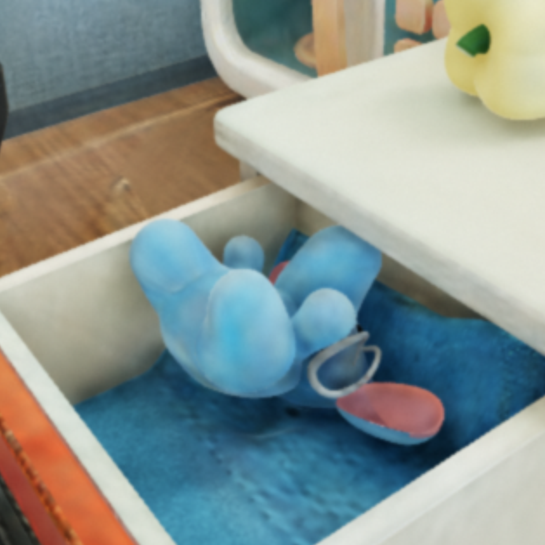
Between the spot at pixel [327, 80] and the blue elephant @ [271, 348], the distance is 111mm.
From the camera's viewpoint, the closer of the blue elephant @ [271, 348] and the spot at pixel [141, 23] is the blue elephant @ [271, 348].
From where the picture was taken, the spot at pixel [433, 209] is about 201mm away.
